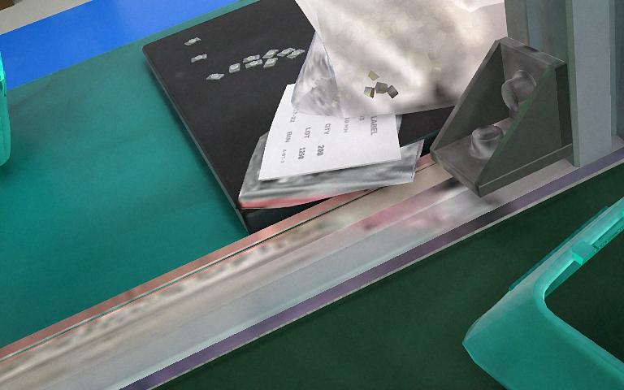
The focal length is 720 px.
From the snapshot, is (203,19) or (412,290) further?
(203,19)

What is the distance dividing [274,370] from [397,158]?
97 millimetres

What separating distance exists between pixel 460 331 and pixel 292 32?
25.2 centimetres

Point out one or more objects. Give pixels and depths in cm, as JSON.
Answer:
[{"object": "white label", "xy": [322, 142], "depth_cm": 30.8}, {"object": "green housing", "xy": [539, 340], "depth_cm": 15.9}]

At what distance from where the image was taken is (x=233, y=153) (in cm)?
32.7

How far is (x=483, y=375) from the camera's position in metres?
0.21

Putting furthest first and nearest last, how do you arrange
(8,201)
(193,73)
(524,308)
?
(193,73)
(8,201)
(524,308)

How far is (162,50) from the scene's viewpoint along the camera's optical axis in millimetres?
466

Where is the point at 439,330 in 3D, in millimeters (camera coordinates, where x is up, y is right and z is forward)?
(-44, 41, 233)

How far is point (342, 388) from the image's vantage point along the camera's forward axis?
0.22 metres

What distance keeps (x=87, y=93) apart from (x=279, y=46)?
0.14 metres

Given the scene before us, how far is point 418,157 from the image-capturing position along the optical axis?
0.28m

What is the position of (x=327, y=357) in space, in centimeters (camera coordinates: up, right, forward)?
(-5.3, 0.5, 23.6)

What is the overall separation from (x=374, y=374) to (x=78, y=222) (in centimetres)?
17.1

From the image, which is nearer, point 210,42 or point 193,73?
point 193,73

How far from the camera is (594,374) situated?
0.15m

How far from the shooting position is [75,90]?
0.48 meters

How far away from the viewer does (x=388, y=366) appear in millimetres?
226
